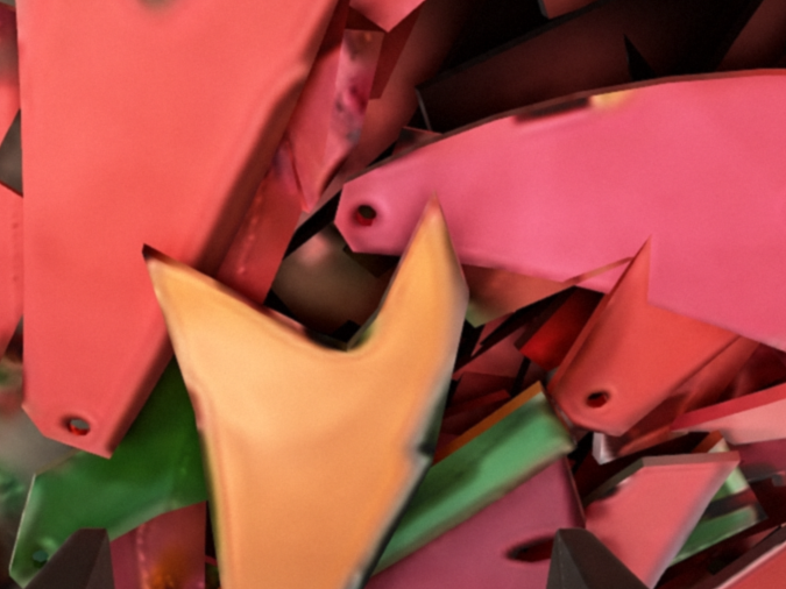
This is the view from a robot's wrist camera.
Quick one: lateral offset from the jaws to the surface at (450, 427)? Use a full sentence.
Answer: Laterally, the surface at (450, 427) lies away from the gripper tips by 0.7 in to the right.
How far ahead, along the approach direction, is the surface at (294, 410) from the gripper fingers? Use a full sentence.
Answer: The axial distance from the jaws to the surface at (294, 410) is 1.3 in.
Compute the distance along the gripper's forward axis from the finger tips to the surface at (450, 427). Use a full sentence.
Answer: Measured along the approach axis, the fingertips are short of the surface at (450, 427) by 1.6 in.
